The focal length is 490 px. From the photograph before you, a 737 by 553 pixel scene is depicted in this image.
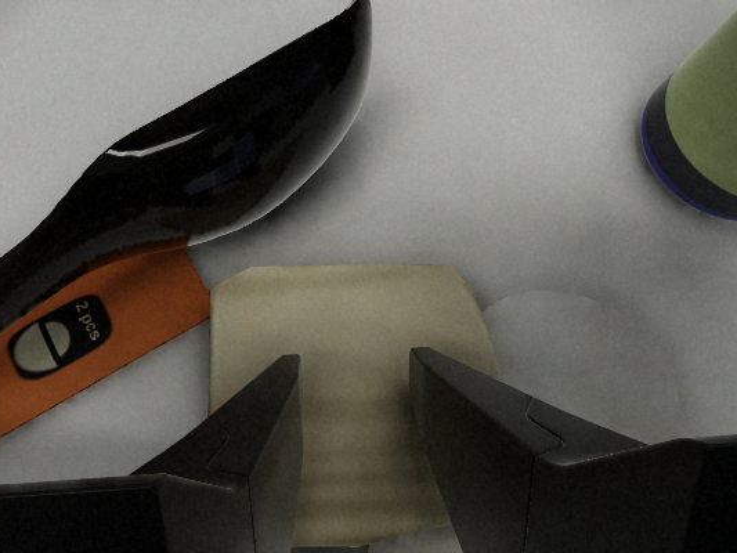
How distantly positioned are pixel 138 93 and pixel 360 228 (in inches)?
3.05

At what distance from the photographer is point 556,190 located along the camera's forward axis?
14.4 cm

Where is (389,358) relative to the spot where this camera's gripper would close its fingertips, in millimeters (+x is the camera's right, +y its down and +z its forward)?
(8, -2, 8)

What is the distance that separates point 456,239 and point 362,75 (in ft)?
0.165

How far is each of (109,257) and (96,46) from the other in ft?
0.269

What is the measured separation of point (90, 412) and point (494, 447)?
9.7 centimetres

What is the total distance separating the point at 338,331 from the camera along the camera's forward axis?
118 mm

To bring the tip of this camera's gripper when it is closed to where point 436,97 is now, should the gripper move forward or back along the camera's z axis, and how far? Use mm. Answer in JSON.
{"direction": "forward", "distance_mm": 40}

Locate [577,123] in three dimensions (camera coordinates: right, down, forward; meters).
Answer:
(0.063, -0.046, 0.151)

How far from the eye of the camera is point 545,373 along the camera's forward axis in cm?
12.5

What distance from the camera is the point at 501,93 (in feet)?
0.499

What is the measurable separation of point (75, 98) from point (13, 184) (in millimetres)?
31

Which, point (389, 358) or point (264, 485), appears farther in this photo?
point (389, 358)

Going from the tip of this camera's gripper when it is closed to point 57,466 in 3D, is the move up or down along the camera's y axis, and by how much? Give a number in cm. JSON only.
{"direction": "down", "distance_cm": 2.3}

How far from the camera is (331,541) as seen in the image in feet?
0.341

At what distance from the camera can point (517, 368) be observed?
0.125 meters

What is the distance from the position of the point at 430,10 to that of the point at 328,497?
0.147 meters

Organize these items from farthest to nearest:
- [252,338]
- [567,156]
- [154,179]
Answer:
[567,156] → [252,338] → [154,179]

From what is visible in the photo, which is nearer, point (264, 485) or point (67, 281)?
point (264, 485)

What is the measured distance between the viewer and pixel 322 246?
0.132 meters

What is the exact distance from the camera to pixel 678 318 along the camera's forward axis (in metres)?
0.136

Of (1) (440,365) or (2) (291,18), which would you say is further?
(2) (291,18)

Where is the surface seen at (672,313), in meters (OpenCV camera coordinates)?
(0.082, 0.010, 0.137)

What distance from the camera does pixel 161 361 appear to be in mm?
120

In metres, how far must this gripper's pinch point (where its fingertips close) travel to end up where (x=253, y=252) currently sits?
0.045

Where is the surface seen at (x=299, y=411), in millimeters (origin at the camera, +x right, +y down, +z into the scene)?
(-13, 26, 92)

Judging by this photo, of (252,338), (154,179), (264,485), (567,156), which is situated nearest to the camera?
(264,485)
